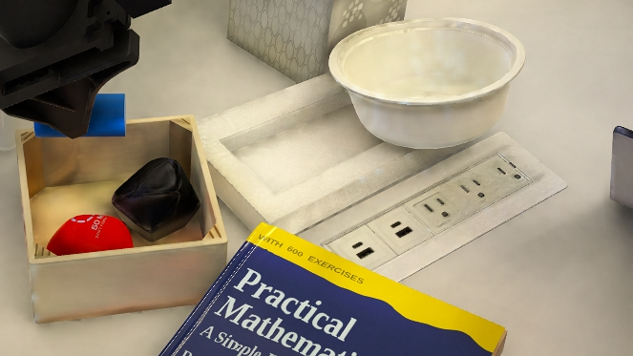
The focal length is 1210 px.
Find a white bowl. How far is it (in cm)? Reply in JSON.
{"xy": [447, 83], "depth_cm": 100.9}
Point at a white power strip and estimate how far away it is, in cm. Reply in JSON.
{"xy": [492, 178], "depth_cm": 96.4}
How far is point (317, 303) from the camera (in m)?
0.80
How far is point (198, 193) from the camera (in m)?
0.89
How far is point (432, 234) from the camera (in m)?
0.92
